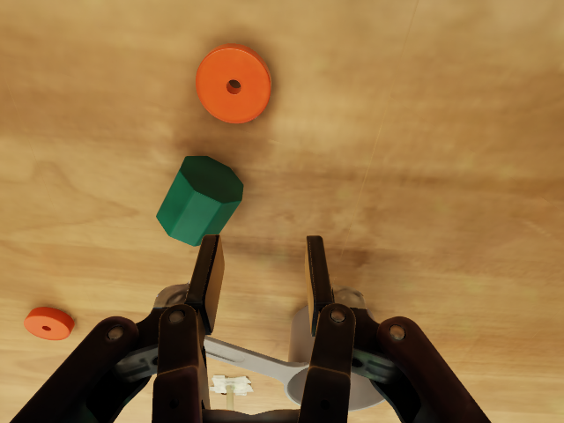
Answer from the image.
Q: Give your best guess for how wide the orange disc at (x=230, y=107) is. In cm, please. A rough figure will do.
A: 4 cm
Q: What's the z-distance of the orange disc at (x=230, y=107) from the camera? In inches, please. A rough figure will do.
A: 7 in
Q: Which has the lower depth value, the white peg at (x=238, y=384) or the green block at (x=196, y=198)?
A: The green block
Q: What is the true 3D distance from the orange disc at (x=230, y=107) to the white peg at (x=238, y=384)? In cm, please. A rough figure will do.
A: 31 cm
